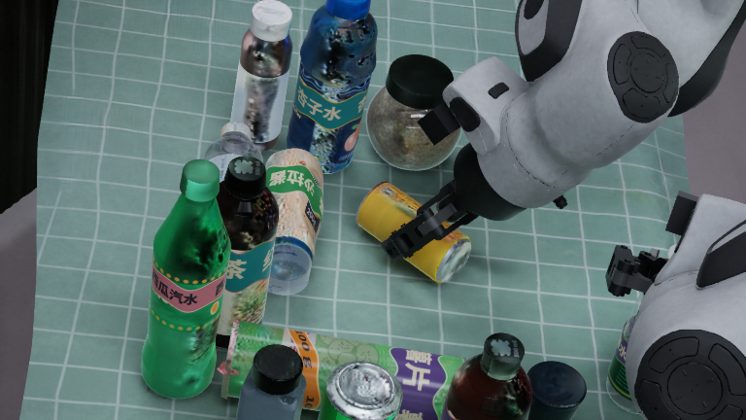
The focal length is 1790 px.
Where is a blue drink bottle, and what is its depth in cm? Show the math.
Location: (344, 63)
Endpoints: (297, 83), (366, 97)
Size in the image = sqrt((366 - 297)^2 + (97 - 83)^2) = 70 px
Real size ≈ 6.6 cm
Depth = focal length * real size / size in the image = 1790 * 6.6 / 70 = 168.8 cm
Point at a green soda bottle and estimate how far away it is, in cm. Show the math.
Location: (179, 315)
Endpoints: (149, 293), (222, 300)
Size in the image = sqrt((222 - 149)^2 + (300 - 293)^2) = 73 px
Real size ≈ 5.8 cm
Depth = focal length * real size / size in the image = 1790 * 5.8 / 73 = 142.2 cm
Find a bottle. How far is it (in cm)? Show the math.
Location: (262, 64)
Endpoints: (235, 87), (285, 94)
Size in the image = sqrt((285 - 235)^2 + (94 - 87)^2) = 50 px
Real size ≈ 4.8 cm
Depth = focal length * real size / size in the image = 1790 * 4.8 / 50 = 171.8 cm
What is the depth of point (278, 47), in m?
1.659
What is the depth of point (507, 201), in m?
1.511
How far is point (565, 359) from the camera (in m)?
1.603
